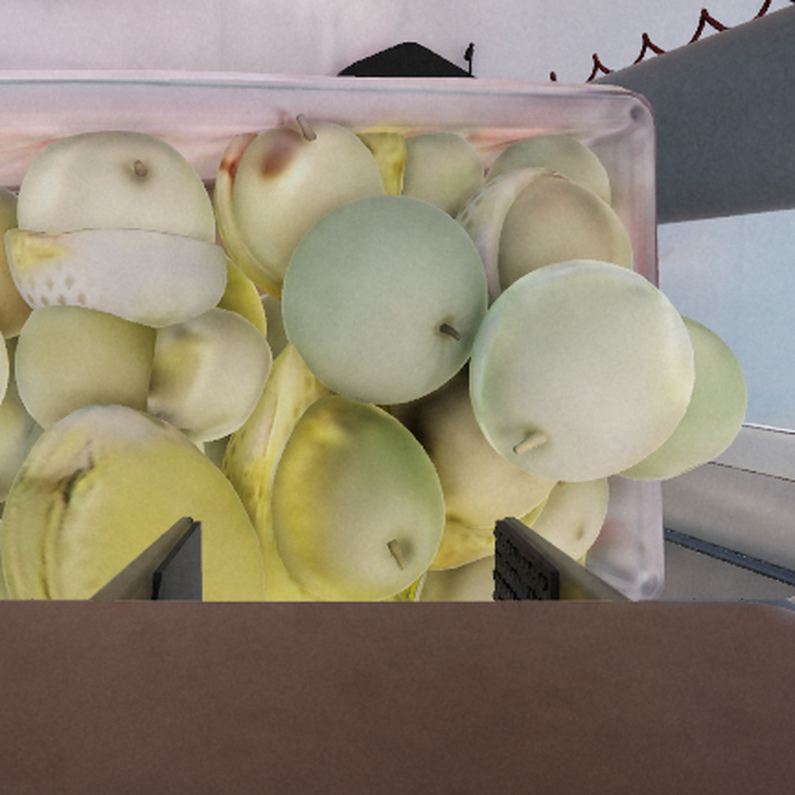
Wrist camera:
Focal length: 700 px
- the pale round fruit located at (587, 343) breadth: 0.091 m
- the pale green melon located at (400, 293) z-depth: 0.299 m
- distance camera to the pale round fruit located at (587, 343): 0.276 m
